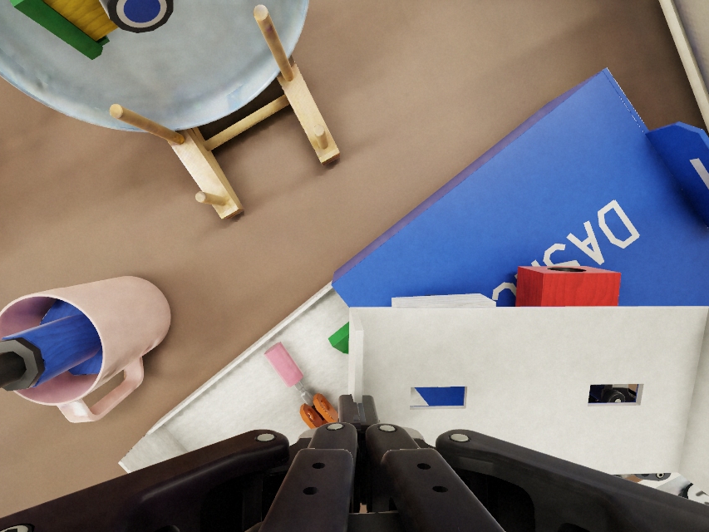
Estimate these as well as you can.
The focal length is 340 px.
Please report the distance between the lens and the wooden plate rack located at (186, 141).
Looks like 273 mm.
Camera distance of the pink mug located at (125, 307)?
Estimated at 263 mm.
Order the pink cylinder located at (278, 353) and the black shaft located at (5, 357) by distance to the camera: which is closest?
Should be the black shaft.
